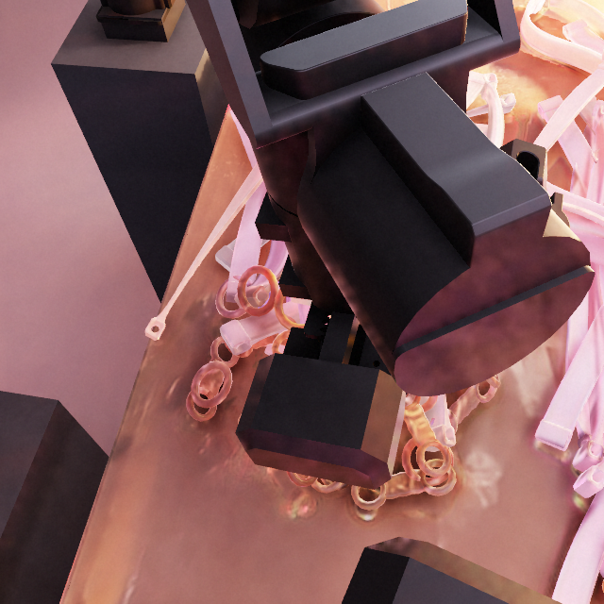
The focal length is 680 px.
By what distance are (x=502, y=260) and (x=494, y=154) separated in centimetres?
2.4

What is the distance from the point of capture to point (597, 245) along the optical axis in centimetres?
43.8

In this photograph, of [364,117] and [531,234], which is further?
[364,117]

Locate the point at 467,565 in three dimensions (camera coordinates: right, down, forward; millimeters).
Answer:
(32, 51, 131)

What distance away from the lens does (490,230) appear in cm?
13.9

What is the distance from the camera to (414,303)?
0.152m

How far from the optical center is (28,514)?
418 mm

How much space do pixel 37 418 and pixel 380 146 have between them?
1.119ft

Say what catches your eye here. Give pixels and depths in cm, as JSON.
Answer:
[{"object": "pinkish ring", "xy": [223, 290], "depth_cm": 43.1}, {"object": "pink strap", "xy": [547, 45], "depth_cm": 56.8}, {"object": "double-ring connector", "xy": [395, 488], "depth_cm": 37.7}]

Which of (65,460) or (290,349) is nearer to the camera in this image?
(290,349)

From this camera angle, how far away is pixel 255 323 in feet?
1.258

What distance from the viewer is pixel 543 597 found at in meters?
0.128

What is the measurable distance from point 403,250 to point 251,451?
13.6 cm

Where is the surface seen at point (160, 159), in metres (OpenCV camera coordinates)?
(-0.148, -0.149, 0.709)

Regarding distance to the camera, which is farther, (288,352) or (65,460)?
(65,460)

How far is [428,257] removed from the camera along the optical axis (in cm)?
15.3

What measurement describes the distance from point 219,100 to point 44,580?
0.459m

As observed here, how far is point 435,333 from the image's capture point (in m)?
0.161
